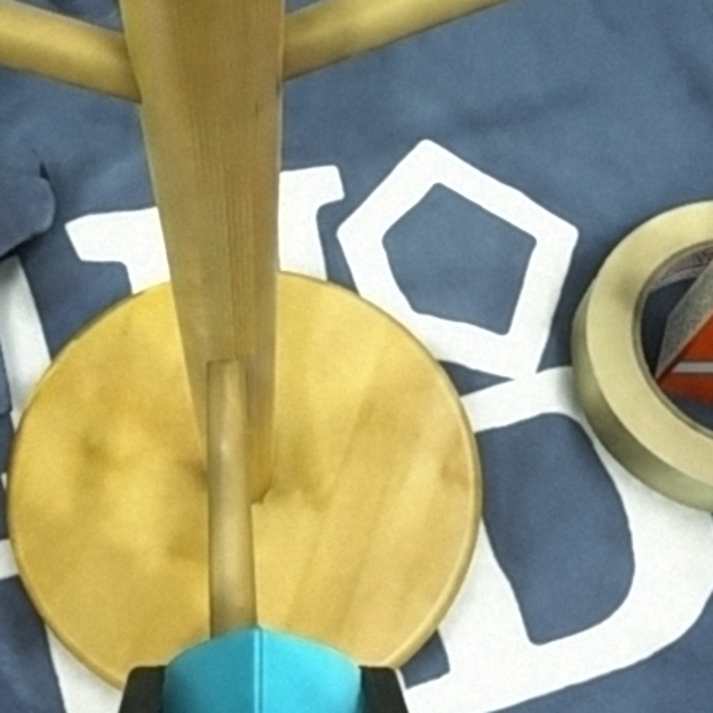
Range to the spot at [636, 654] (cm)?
34.2 cm
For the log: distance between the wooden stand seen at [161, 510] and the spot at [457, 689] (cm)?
11.5 cm
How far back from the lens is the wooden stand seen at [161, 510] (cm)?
33.5 cm
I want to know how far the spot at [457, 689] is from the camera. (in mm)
331 mm
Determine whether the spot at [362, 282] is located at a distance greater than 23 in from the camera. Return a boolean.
false
